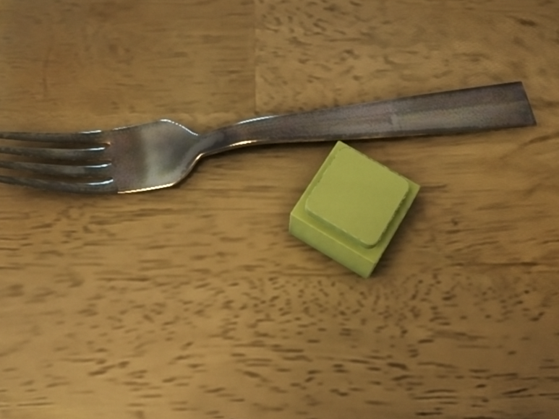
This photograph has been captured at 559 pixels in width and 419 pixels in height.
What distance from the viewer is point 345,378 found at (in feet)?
0.74

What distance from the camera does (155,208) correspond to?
0.25m

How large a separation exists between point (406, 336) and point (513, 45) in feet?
0.42

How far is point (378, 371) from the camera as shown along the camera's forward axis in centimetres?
22.8

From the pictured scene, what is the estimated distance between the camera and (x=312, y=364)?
228mm

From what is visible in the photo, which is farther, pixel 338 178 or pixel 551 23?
pixel 551 23

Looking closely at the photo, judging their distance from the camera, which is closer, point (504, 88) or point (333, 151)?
point (333, 151)

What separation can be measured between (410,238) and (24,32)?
6.67 inches

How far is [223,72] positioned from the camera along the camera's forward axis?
0.27 meters

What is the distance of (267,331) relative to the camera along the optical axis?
232 millimetres

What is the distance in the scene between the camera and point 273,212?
24.6 centimetres

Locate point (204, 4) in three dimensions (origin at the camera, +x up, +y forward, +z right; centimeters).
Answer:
(8.4, 27.7, -3.1)

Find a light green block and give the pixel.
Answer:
[346, 183]

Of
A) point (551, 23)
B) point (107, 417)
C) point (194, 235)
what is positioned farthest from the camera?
point (551, 23)

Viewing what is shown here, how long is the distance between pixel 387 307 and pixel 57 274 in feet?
0.37

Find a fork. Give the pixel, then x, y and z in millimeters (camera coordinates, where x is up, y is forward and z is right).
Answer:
(138, 150), at (22, 251, -51)

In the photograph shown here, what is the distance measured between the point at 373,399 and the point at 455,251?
0.193 feet

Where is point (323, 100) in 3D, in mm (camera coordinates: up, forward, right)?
(42, 263, 17)

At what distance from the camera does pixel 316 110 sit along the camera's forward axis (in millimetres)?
251
